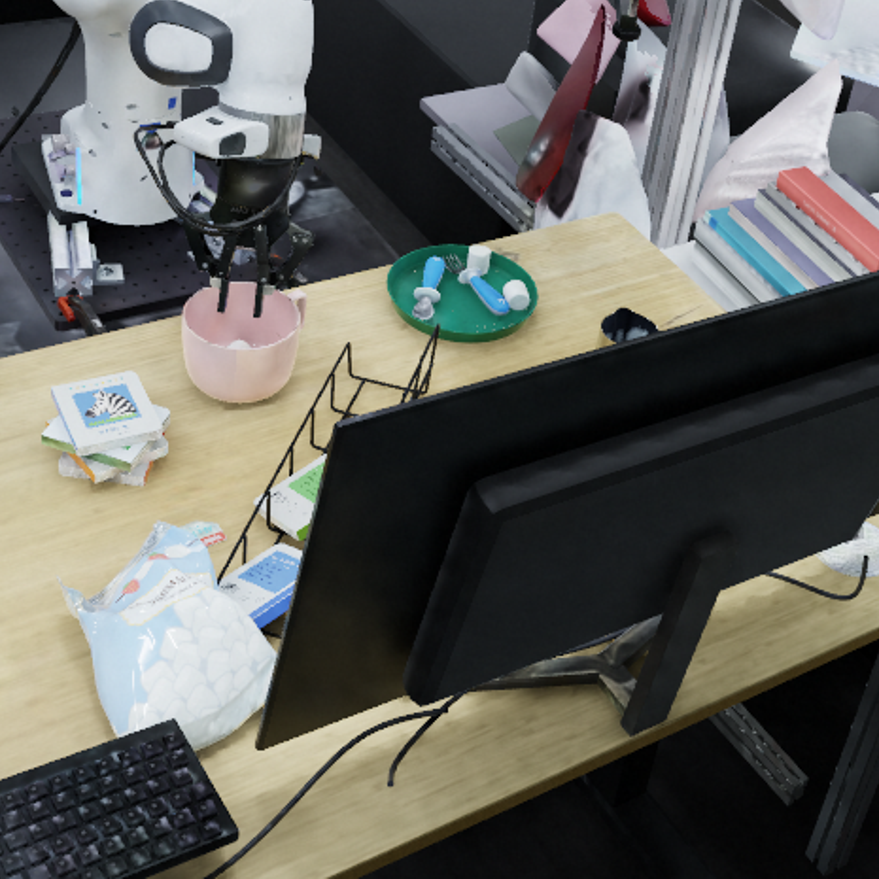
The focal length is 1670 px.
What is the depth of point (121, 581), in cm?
154.1
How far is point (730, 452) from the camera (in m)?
1.329
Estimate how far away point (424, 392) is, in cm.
189.8
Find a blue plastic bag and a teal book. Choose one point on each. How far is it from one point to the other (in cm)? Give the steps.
Blue plastic bag: at (152, 666), depth ≈ 144.2 cm
Teal book: at (730, 233), depth ≈ 221.4 cm
Difference in the image plane ≈ 69.7 cm
Depth difference = 221.4 − 144.2 = 77.2 cm
Total distance = √(difference in the image plane² + depth difference²) = √(69.7² + 77.2²) = 104.0 cm
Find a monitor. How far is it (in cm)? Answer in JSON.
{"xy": [728, 430], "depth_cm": 131.4}
